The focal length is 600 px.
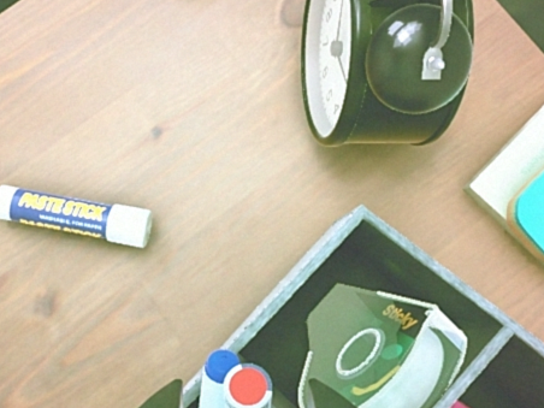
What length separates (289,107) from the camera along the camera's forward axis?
346 mm

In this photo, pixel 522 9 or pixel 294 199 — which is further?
pixel 522 9

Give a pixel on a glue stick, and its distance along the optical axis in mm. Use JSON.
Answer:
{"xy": [87, 218], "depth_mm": 312}

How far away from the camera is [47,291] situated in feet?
1.063

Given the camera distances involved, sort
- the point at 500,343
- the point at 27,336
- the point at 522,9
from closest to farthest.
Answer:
the point at 500,343 < the point at 27,336 < the point at 522,9

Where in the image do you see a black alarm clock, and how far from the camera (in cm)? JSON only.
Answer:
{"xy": [394, 80], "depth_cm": 23.7}

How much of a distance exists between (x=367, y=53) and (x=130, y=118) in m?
0.155

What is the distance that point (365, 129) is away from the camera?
27.7cm

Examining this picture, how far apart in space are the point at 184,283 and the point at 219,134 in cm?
8.7

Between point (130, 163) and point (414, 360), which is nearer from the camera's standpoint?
point (414, 360)

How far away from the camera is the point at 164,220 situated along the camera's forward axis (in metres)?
0.333

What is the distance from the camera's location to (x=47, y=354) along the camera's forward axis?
0.320 m

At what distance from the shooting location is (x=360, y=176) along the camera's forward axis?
34.3 centimetres

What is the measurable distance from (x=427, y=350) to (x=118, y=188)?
0.611 feet

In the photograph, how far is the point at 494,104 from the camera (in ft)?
1.160

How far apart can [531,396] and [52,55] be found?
309 mm

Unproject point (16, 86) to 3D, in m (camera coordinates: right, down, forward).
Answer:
(-0.149, -0.069, 0.338)

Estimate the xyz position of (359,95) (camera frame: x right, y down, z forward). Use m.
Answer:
(0.037, -0.046, 0.258)

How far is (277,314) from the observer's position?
0.326 m
